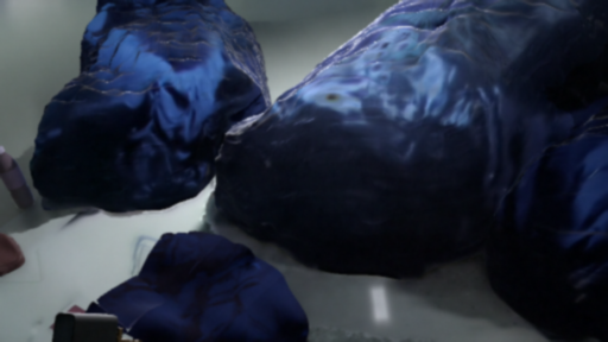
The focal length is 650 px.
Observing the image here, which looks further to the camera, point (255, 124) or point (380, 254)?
point (255, 124)

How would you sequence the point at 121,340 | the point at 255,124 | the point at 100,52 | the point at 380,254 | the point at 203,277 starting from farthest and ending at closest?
the point at 100,52
the point at 255,124
the point at 380,254
the point at 203,277
the point at 121,340

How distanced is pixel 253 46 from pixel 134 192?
76.2 centimetres

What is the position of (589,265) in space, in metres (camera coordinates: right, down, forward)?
(0.569, 0.188, 1.291)

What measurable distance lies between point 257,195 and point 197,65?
1.940ft

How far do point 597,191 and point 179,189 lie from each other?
1143 mm

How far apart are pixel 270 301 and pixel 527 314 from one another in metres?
0.546

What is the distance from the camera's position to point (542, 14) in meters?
1.673

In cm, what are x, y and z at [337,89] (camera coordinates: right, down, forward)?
(8.0, -19.2, 153.1)

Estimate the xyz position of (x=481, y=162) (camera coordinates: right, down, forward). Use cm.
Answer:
(39.0, -2.0, 142.3)

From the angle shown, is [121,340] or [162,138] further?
[162,138]

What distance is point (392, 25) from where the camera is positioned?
1.718 metres

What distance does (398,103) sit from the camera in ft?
4.823

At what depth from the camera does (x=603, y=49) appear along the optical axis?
5.674ft

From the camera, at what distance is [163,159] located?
6.413 feet

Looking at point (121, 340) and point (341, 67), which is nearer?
point (121, 340)

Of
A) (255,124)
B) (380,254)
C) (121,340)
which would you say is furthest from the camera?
(255,124)

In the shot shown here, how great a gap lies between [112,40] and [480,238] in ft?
4.924

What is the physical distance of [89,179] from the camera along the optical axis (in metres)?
1.983

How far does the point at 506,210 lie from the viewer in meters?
1.458

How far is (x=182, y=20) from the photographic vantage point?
8.160 feet

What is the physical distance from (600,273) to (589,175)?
25.0cm

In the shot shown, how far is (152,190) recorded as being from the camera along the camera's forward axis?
1945 millimetres
